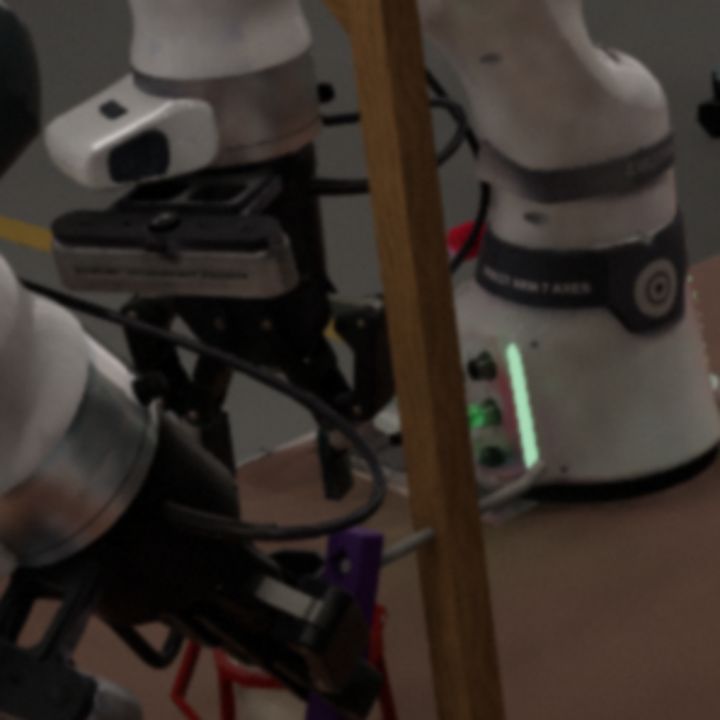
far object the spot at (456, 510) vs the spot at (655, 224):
The spot at (655, 224)
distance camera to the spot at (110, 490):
1.55 metres
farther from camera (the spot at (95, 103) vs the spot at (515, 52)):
The spot at (515, 52)
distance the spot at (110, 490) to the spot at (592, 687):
0.77 metres
